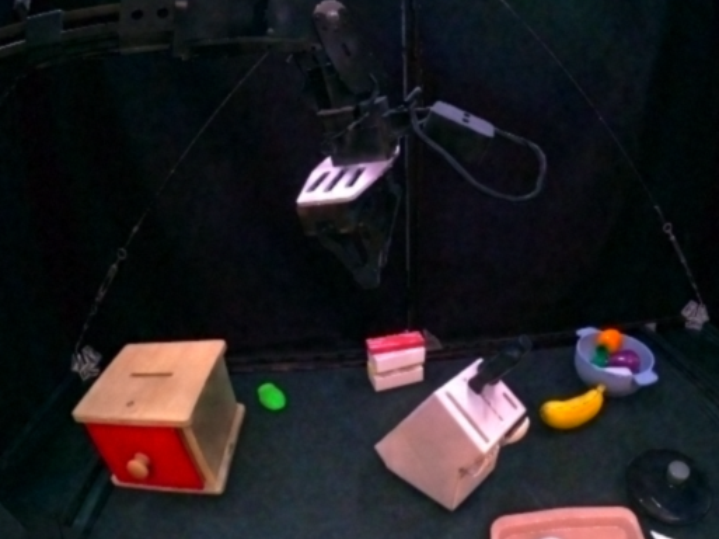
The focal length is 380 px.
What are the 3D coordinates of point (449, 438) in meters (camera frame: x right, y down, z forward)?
(0.072, 0.138, 0.286)

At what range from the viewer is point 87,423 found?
30.8cm

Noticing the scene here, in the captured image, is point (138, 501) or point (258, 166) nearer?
point (138, 501)

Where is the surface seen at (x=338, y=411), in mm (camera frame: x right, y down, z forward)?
(-29, 183, 474)

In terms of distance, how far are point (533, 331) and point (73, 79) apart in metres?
0.848

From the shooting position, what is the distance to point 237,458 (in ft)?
1.305

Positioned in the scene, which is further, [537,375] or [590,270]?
[590,270]

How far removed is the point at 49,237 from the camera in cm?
49.1

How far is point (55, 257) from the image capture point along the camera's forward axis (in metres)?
0.505

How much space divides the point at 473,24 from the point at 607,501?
59.4 centimetres

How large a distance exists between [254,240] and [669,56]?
736 mm

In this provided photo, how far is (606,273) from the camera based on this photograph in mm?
551

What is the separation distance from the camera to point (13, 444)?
1.167 ft

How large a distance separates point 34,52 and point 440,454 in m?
0.414

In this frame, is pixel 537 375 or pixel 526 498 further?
pixel 537 375

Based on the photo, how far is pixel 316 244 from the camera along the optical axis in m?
0.528

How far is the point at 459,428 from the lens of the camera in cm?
27.4
